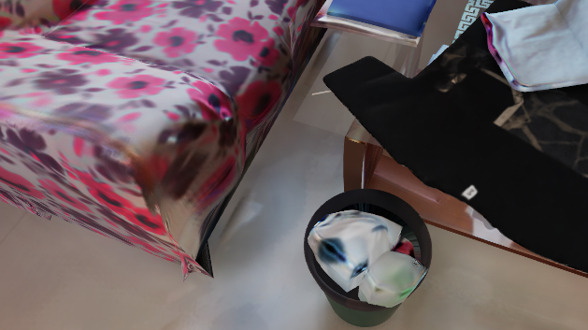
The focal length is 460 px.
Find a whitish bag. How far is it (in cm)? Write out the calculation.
Pixel: (386, 273)
Edge pixels: (370, 266), (409, 294)
Size in the image = √((409 − 370)² + (294 − 266)²) = 48 px
Real size ≈ 9.2 cm
Distance = focal length × real size ÷ size in the image = 460 × 9.2 ÷ 48 = 88.2 cm
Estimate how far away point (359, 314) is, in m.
1.000
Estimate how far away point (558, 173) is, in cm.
83.8
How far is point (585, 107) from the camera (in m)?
0.924
